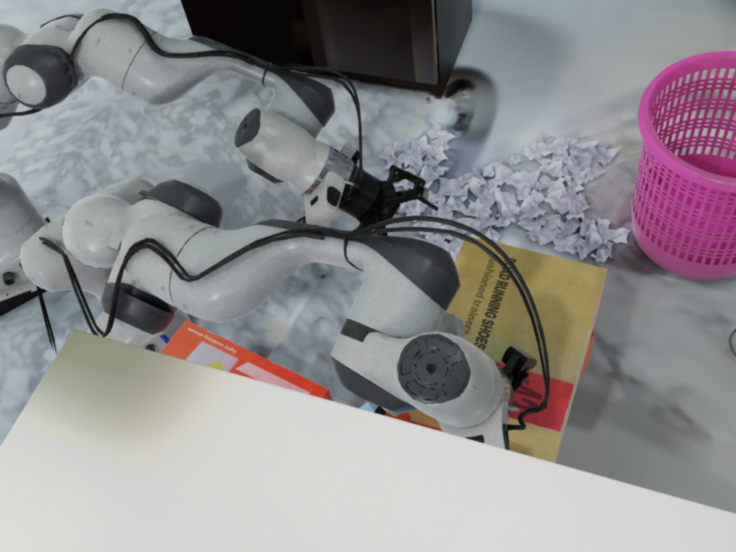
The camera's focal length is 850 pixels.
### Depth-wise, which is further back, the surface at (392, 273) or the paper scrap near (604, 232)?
paper scrap near (604, 232)

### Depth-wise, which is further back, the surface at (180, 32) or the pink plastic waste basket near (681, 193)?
surface at (180, 32)

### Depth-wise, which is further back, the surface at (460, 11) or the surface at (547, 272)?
surface at (460, 11)

